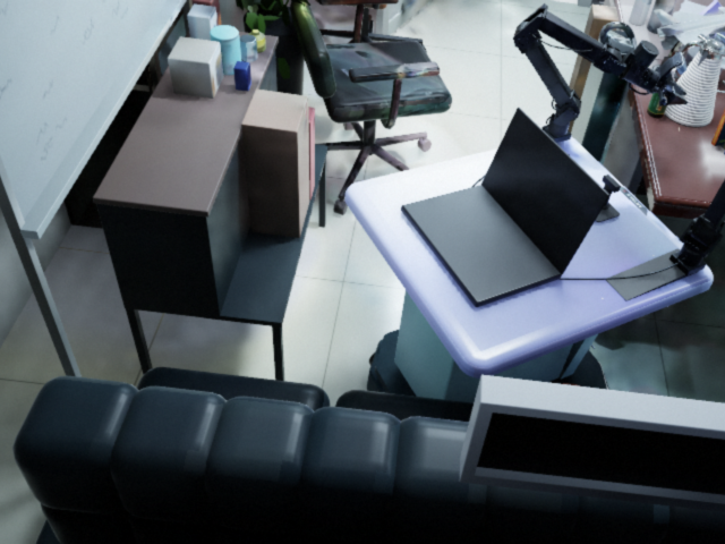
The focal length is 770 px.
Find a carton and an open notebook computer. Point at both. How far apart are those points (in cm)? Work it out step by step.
Carton: at (274, 134), depth: about 219.7 cm
Open notebook computer: at (517, 194), depth: about 203.6 cm
Difference across the image: about 69.8 cm
Depth difference = 219.7 - 203.6 = 16.1 cm
Distance = sqrt(difference across the image^2 + depth difference^2) = sqrt(69.8^2 + 16.1^2) = 71.6 cm
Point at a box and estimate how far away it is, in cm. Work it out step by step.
Position in the image: (203, 81)
Edge pixels: (192, 96), (199, 39)
Size in pixels = sqrt((199 - 192)^2 + (96 - 39)^2) = 57 px
Physical size: about 16.5 cm
Depth = focal length * physical size / size in pixels = 770 * 16.5 / 57 = 222.9 cm
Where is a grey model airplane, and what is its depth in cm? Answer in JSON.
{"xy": [684, 33], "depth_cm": 258.6}
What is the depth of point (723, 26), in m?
2.555
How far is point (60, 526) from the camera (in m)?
1.534
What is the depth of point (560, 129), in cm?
233.0
